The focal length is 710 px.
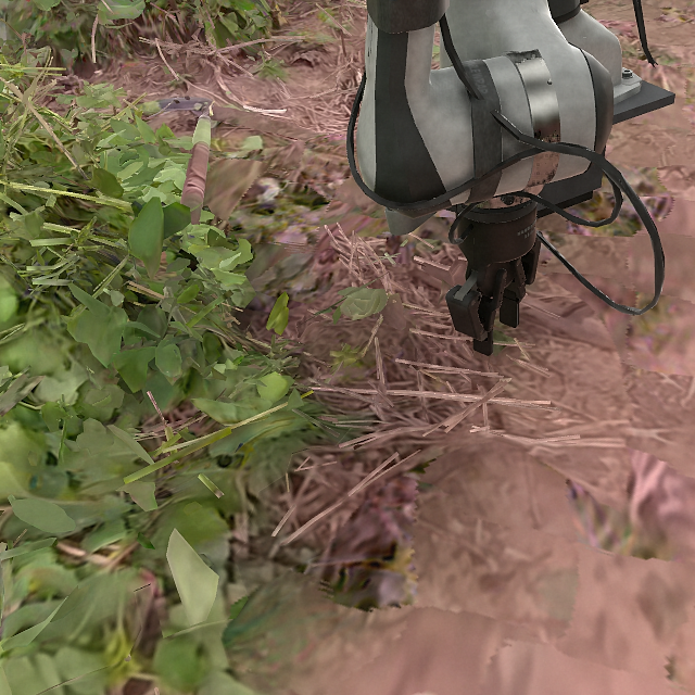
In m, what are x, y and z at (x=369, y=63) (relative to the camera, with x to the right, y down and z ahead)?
(0.015, -0.190, 0.478)

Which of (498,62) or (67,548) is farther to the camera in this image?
(67,548)

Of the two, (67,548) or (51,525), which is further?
(67,548)

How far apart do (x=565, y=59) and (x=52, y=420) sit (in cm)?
52.9

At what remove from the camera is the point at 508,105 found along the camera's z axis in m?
0.475

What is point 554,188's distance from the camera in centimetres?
92.7

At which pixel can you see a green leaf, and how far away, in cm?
(363, 300), 78.8 cm

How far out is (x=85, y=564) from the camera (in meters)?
0.581

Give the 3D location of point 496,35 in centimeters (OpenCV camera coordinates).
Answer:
(10.7, -22.5, 51.3)

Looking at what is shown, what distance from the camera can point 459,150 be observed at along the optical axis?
0.479m

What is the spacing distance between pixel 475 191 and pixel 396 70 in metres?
0.103

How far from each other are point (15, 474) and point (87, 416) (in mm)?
96

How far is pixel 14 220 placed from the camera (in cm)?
81.2

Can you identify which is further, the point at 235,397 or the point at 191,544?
the point at 235,397

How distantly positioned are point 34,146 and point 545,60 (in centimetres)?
75.8

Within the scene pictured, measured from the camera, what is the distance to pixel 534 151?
1.538 ft

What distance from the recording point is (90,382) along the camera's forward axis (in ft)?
2.511

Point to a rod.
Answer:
(201, 154)

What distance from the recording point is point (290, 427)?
0.688 meters
